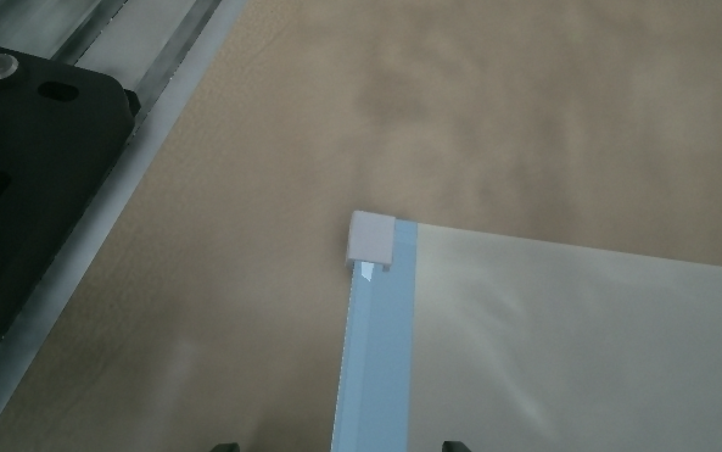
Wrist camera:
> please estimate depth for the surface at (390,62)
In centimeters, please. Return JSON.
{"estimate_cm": 15.8}
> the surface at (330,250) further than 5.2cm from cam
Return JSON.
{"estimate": true}
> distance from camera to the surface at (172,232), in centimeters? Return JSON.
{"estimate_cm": 11.9}
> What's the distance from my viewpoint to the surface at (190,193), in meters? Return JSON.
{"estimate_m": 0.125}
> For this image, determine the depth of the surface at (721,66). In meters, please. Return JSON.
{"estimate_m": 0.177}
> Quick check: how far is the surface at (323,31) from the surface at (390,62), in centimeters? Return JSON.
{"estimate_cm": 2.7}
